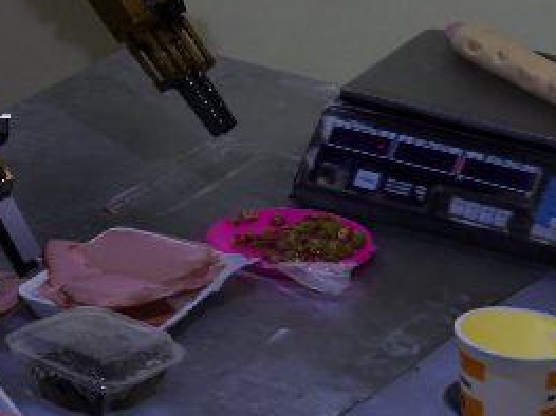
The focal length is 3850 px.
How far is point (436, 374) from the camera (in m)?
3.84
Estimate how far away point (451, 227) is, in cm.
415.2
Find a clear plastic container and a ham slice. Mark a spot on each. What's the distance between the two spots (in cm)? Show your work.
Clear plastic container: at (123, 372), depth ≈ 368.3 cm
Ham slice: at (98, 286), depth ≈ 392.6 cm
Difference in the image plane ≈ 7.4 cm
Depth difference = 392.6 − 368.3 = 24.3 cm
Distance = √(difference in the image plane² + depth difference²) = √(7.4² + 24.3²) = 25.4 cm
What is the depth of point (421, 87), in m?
4.28
